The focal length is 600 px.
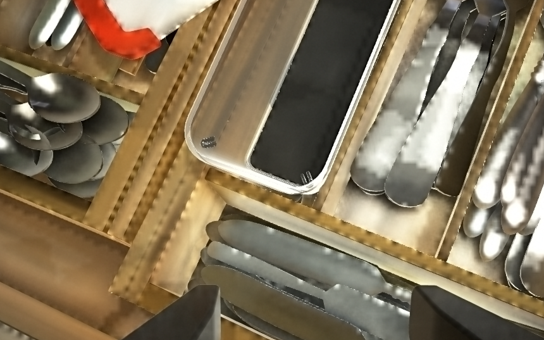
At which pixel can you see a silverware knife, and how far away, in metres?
(336, 334), 0.312 metres

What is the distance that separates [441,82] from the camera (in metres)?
0.36

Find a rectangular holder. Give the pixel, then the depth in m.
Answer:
(275, 136), 0.348 m

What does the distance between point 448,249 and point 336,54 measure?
131 mm

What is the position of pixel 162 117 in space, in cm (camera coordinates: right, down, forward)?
(-6.1, -2.9, 33.7)

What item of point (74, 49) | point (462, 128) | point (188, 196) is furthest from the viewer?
point (74, 49)

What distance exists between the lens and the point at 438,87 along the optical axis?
34.7cm

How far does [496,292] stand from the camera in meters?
0.28

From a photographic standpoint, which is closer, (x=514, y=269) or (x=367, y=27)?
(x=514, y=269)

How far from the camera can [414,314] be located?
0.11 metres

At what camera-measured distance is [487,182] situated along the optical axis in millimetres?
320

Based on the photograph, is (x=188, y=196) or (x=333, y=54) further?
(x=333, y=54)

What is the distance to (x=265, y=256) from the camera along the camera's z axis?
334mm

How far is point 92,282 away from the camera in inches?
14.79

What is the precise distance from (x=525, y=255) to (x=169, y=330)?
0.28 m

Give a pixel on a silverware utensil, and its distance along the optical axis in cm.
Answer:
(437,122), 34.2 cm

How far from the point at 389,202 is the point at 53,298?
216 mm

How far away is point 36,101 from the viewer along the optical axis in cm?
34.8

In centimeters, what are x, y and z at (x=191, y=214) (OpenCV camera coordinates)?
(-4.4, 2.4, 32.4)

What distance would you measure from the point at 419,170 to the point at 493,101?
0.236 ft
